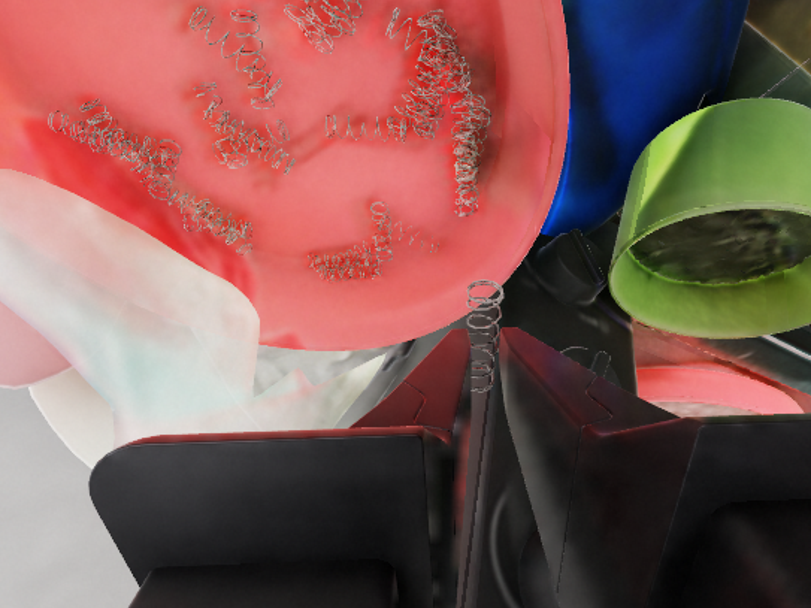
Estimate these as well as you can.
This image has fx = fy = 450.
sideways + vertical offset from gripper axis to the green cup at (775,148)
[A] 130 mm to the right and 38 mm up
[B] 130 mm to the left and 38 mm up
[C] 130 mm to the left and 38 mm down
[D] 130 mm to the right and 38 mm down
[A] 130 mm to the right and 38 mm up
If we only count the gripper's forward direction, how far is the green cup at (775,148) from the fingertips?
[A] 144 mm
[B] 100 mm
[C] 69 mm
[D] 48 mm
[B] 100 mm
